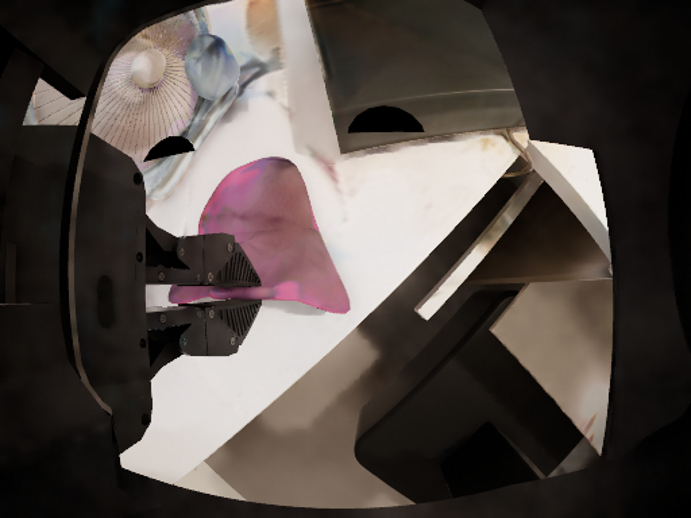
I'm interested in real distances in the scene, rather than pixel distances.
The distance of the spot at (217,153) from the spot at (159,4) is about 0.304 metres.
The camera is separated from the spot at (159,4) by 0.020 metres.
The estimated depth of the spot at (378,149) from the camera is 0.273 metres.
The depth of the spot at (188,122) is 0.271 metres.
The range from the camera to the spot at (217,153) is 0.288 metres.
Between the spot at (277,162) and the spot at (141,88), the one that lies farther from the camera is the spot at (277,162).
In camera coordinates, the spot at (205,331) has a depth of 0.130 metres.
